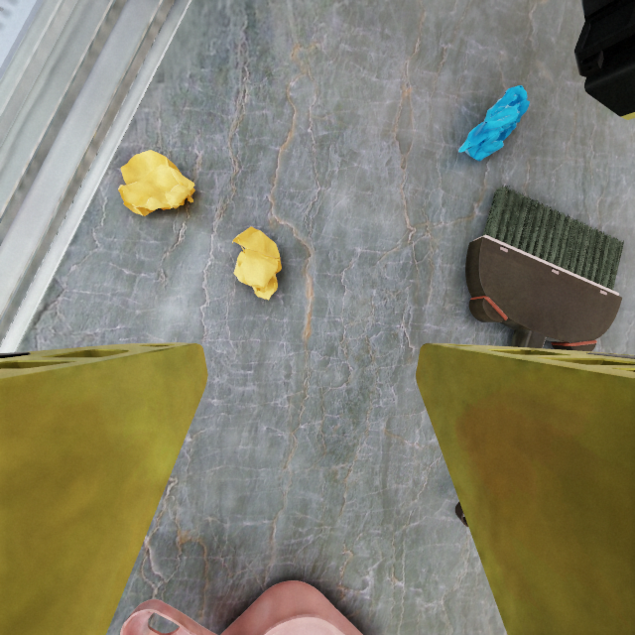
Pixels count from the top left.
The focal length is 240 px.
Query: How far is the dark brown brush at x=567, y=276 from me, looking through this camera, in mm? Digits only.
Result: 215
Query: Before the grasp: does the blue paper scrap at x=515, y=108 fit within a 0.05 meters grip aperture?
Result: Yes
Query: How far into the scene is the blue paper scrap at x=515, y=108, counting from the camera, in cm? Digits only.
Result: 18.9
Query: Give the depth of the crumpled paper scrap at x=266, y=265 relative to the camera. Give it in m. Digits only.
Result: 0.175
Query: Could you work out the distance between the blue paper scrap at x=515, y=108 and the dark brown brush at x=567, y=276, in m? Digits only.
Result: 0.148
